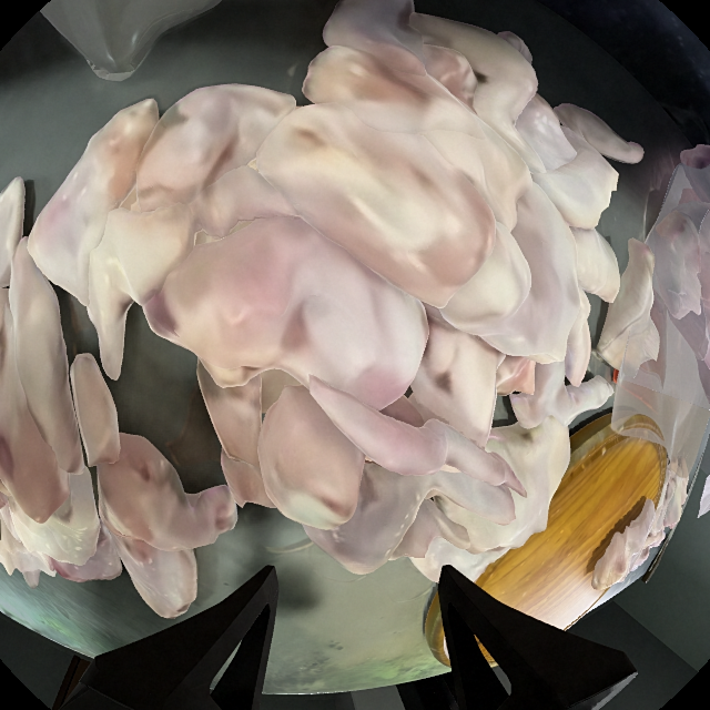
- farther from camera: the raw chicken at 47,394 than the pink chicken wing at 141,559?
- No.
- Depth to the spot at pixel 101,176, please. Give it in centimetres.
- 8.9 centimetres.
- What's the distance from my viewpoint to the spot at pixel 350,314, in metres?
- 0.088 metres.
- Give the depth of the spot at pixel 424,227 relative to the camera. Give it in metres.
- 0.074 metres.
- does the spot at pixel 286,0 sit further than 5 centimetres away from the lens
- Yes.
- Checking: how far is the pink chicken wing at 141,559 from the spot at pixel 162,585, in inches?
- 0.8 inches.
